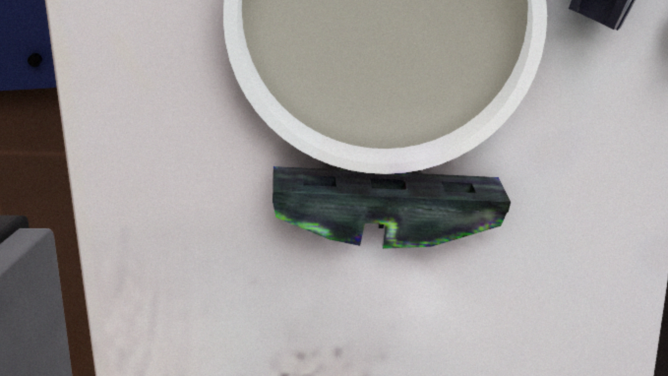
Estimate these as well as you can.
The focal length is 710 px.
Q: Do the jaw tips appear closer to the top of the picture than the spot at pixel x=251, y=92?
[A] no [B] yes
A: A
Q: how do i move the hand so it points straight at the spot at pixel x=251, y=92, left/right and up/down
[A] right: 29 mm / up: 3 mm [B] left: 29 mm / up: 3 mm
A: B
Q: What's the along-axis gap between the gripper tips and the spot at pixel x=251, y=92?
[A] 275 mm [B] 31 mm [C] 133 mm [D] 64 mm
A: C
